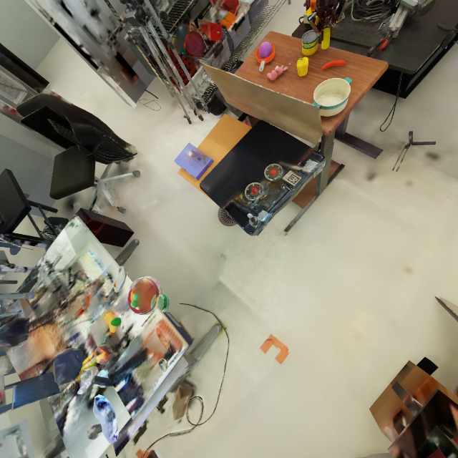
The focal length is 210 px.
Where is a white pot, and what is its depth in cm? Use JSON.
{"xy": [334, 94], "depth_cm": 84.9}
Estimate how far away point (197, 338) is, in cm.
156.9
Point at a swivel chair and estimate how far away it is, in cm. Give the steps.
Position in the image: (75, 173)
Opposite edges: (49, 196), (95, 116)
Apparent size = √((95 − 49)² + (196 − 116)²) = 92 px
Real size ≈ 79.3 cm
Depth = focal length × real size ÷ apparent size = 210 × 79.3 ÷ 92 = 181.0 cm
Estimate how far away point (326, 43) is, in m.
0.864
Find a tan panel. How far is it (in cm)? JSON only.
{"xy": [298, 114], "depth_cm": 80.3}
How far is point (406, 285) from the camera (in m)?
1.227
